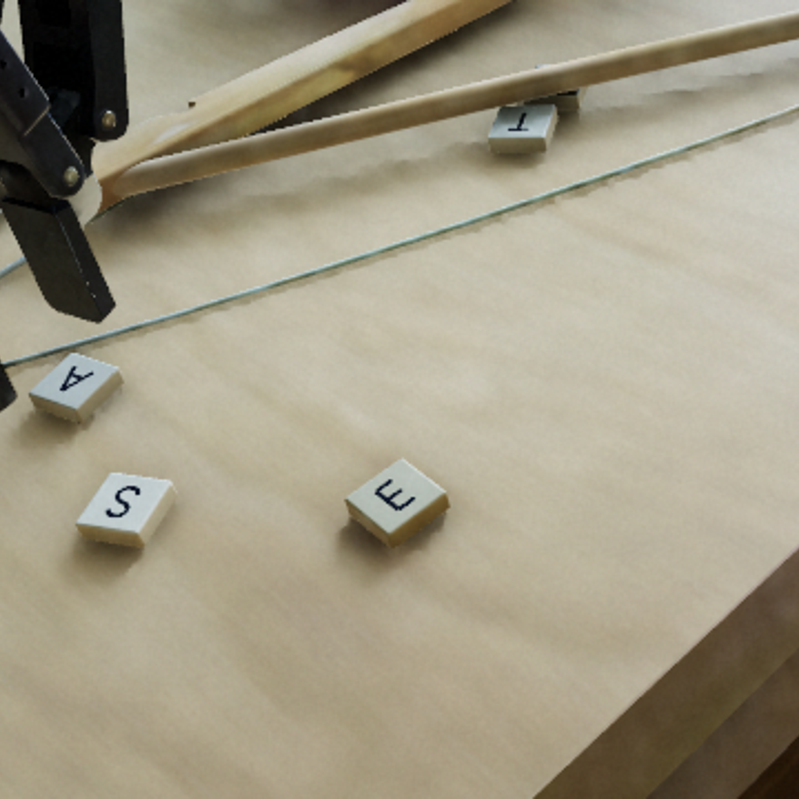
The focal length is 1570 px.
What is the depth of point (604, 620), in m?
0.362
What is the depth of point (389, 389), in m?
0.432
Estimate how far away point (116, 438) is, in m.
0.435
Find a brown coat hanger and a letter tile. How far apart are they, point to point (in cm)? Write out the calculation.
Brown coat hanger: at (354, 54), depth ≈ 53.8 cm
Letter tile: at (69, 393), depth ≈ 44.2 cm
Difference across the image ≈ 13.5 cm
Depth difference = 53.8 - 44.2 = 9.6 cm
Straight-line distance = √(difference across the image² + depth difference²) = √(13.5² + 9.6²) = 16.6 cm
